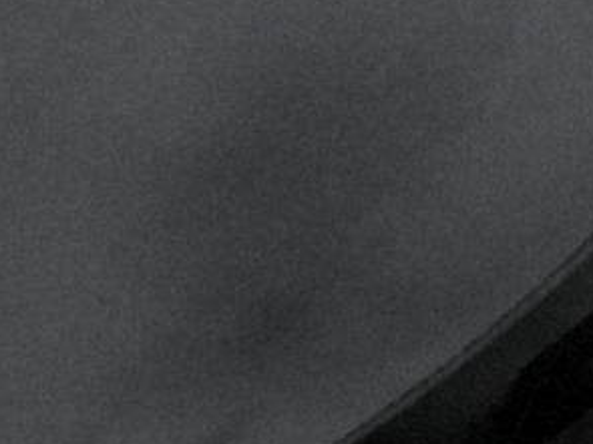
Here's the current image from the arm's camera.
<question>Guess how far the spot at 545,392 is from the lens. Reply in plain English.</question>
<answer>The spot at 545,392 lies at roughly 0.737 m from the camera.</answer>
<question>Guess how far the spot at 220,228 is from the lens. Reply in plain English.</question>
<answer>The spot at 220,228 lies at roughly 0.160 m from the camera.</answer>
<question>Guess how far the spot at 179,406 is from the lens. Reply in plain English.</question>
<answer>The spot at 179,406 lies at roughly 0.228 m from the camera.</answer>
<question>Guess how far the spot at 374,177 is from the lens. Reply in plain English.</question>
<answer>The spot at 374,177 lies at roughly 0.165 m from the camera.</answer>
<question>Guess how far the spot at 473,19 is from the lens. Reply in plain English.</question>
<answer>The spot at 473,19 lies at roughly 0.134 m from the camera.</answer>
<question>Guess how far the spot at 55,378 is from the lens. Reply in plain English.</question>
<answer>The spot at 55,378 lies at roughly 0.188 m from the camera.</answer>
